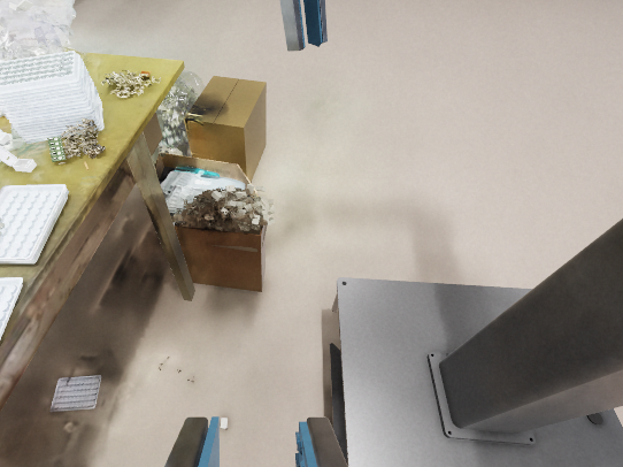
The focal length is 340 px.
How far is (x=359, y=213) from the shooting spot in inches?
58.32

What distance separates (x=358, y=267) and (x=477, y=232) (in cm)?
53.5

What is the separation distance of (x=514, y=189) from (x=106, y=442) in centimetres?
184.4

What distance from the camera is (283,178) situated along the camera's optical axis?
61.87 inches

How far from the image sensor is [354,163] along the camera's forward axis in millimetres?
1687

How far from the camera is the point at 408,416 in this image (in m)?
0.732

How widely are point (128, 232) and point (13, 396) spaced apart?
655 millimetres

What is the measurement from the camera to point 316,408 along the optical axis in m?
0.966

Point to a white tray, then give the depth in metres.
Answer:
[22, 216], 0.408 metres

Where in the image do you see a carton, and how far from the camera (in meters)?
[229,114], 1.298 meters

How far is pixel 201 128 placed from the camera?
1.277 m

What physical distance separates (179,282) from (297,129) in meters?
1.115

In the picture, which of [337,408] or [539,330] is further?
[337,408]

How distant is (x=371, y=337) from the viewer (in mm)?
835

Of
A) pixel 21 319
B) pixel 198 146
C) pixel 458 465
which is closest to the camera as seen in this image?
pixel 21 319

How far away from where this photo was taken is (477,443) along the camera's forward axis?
0.720 meters

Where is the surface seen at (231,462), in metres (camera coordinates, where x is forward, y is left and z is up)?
(0.848, 0.215, -0.611)

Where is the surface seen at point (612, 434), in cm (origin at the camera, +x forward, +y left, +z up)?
(77.1, -60.4, -41.3)
